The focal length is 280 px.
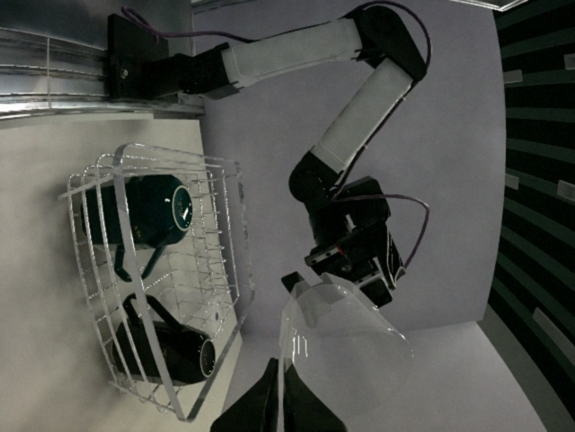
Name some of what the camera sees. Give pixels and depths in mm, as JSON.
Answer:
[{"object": "clear dish rack", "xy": [156, 348], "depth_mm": 222}, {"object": "clear cup", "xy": [325, 328], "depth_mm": 139}]

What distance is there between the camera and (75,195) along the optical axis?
0.261 metres

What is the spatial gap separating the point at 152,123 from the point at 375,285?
458 mm

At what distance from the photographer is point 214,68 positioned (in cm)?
34.9

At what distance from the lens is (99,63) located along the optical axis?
0.281 metres

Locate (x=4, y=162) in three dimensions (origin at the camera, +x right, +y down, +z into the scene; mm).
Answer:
(-259, -49, 158)

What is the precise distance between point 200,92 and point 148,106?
13.3cm

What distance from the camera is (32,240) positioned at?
19.3cm

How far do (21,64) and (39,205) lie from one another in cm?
14.9

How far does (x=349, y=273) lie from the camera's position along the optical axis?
0.363 m

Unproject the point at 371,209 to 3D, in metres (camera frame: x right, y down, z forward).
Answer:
(0.121, -0.010, 0.391)

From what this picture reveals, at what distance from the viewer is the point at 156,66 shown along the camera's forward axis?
1.173 feet

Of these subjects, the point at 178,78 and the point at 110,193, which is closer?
the point at 110,193

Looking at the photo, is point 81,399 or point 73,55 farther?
point 73,55

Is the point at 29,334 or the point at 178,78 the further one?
the point at 178,78

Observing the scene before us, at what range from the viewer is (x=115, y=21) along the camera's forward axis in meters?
0.281

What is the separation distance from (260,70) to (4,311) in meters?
0.416

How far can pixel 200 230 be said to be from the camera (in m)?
0.640
